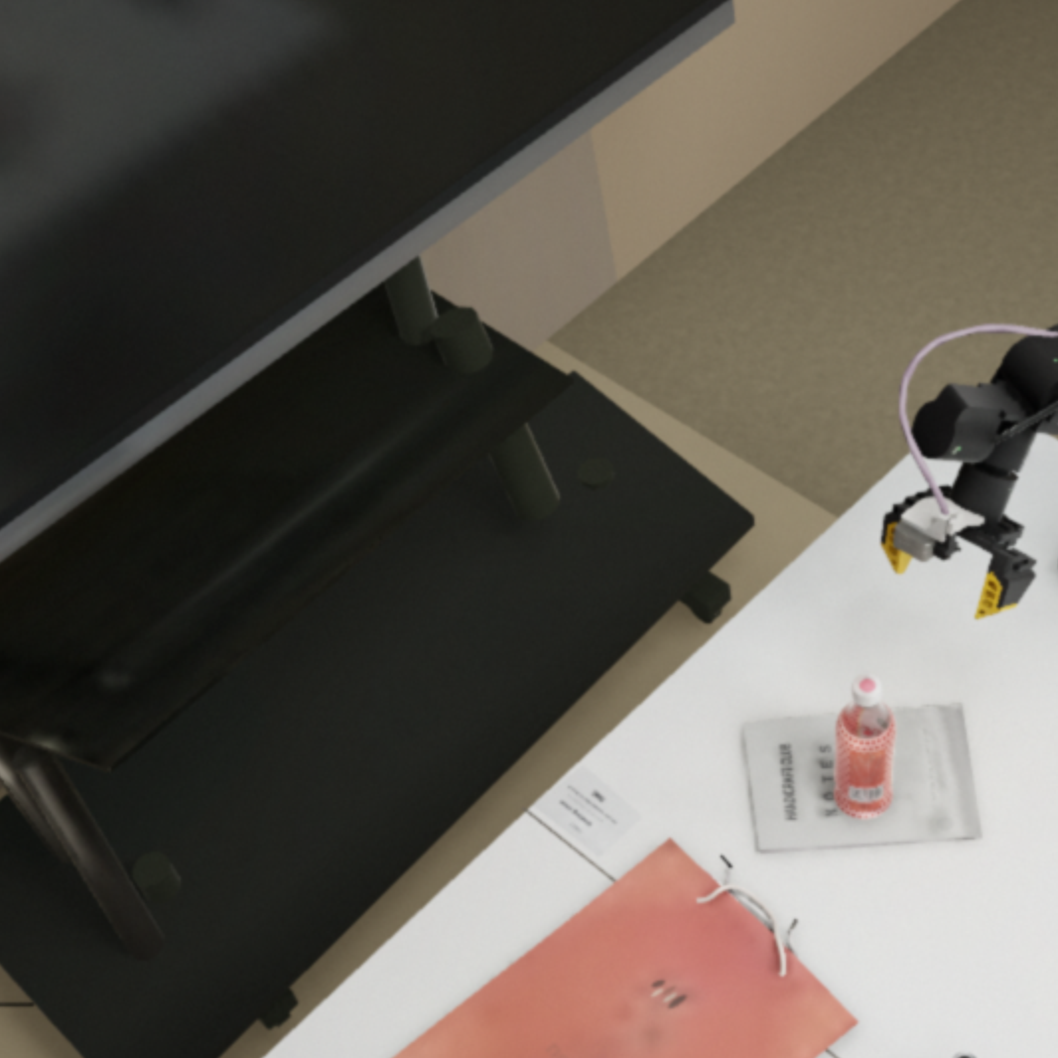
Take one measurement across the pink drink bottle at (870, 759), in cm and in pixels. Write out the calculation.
Real size ≈ 5.9 cm
Opposite edges: (836, 758), (893, 761)
Size in the image = √((893 − 836)² + (761 − 758)²) = 57 px
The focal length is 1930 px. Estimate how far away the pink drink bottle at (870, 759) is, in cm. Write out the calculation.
Depth = focal length × real size ÷ size in the image = 1930 × 5.9 ÷ 57 = 199.8 cm
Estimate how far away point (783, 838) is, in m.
2.101
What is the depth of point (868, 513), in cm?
237.5
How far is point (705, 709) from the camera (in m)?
2.233
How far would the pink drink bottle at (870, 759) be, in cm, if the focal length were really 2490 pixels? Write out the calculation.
Depth = focal length × real size ÷ size in the image = 2490 × 5.9 ÷ 57 = 257.7 cm
